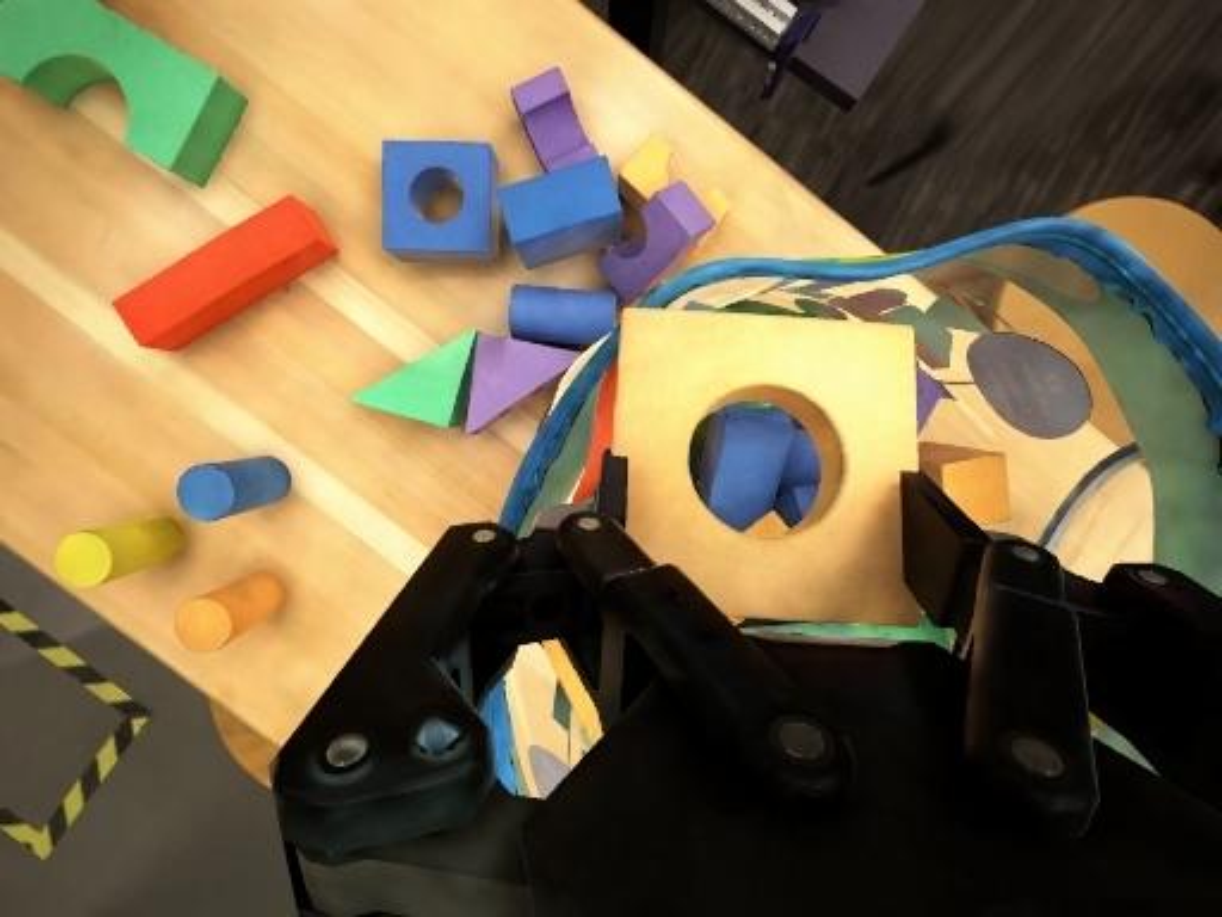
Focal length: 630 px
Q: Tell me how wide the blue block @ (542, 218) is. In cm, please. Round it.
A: About 7 cm
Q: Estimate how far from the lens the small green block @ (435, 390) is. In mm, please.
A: About 447 mm
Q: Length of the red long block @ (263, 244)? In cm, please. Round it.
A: About 15 cm
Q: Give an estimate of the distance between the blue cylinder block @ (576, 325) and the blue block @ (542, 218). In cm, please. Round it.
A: About 8 cm
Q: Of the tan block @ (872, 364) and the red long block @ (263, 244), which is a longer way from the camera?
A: The red long block
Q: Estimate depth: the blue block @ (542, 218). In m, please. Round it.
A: About 0.40 m
